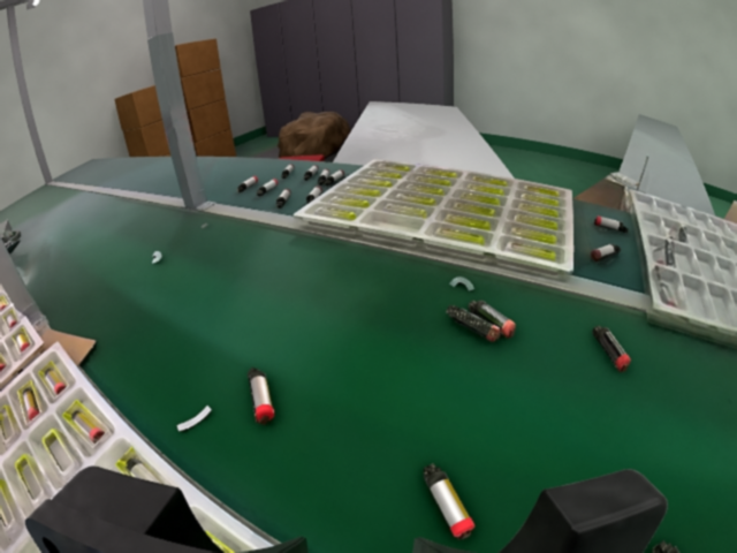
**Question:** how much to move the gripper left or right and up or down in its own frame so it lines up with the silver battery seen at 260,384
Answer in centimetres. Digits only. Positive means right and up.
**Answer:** [-9.9, -2.5]

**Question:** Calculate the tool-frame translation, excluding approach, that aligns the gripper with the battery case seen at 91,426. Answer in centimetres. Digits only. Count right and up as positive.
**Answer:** [-27.4, -6.0]

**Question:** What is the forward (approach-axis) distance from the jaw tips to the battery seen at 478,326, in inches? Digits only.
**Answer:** 10.5

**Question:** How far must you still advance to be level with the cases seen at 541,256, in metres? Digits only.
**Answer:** 0.361

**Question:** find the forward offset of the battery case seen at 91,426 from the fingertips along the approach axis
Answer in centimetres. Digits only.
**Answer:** 14.5

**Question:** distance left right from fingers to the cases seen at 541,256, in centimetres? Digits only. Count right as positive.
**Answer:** 25.3

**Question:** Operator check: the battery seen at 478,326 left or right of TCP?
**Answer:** right

